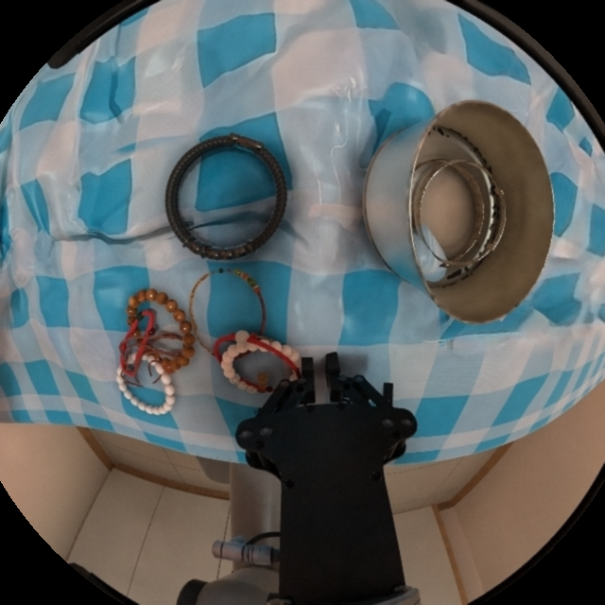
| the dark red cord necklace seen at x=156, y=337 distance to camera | 162 millimetres |
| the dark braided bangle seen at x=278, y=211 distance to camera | 128 millimetres |
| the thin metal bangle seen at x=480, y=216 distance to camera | 113 millimetres |
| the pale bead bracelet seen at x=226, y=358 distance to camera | 150 millimetres |
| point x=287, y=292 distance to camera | 149 millimetres |
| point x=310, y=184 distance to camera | 124 millimetres |
